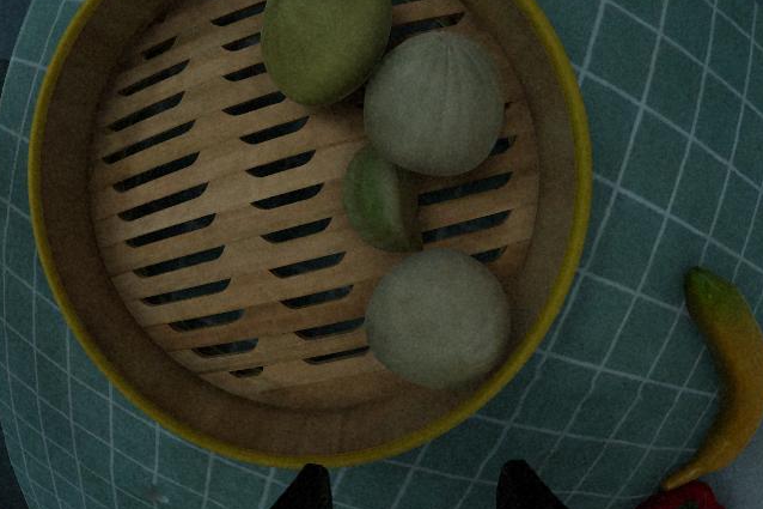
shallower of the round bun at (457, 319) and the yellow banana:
round bun
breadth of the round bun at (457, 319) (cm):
4.8
